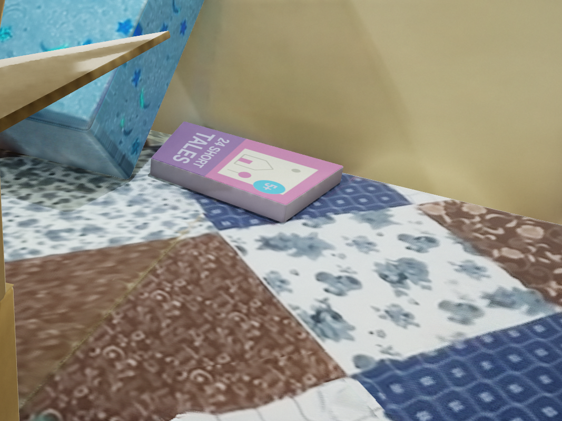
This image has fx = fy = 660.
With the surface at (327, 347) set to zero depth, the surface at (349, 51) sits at 28.5 centimeters.
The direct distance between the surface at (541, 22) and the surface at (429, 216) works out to 22.2 centimeters.
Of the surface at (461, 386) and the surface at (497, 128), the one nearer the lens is the surface at (461, 386).
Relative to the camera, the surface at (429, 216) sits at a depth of 65.0 centimeters.
